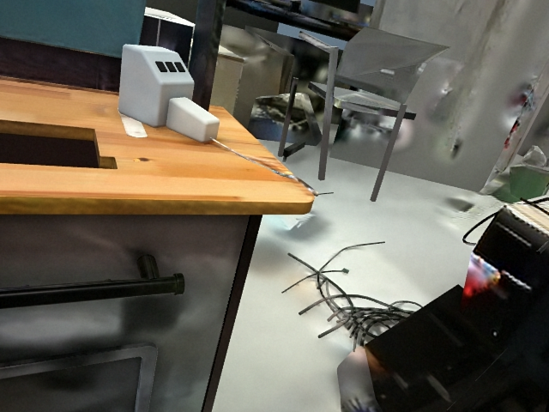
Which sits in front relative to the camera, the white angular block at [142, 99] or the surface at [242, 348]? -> The white angular block at [142, 99]
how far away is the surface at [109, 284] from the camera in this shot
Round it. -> Roughly 27 centimeters
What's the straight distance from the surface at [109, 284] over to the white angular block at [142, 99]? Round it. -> Roughly 21 centimeters
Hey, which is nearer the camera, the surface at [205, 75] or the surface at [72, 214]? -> The surface at [72, 214]
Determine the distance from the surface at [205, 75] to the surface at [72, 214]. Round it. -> Roughly 25 centimeters
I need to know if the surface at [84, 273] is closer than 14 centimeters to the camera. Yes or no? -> No
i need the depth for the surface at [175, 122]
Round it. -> Roughly 41 centimeters
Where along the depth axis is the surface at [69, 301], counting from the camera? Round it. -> Roughly 26 centimeters
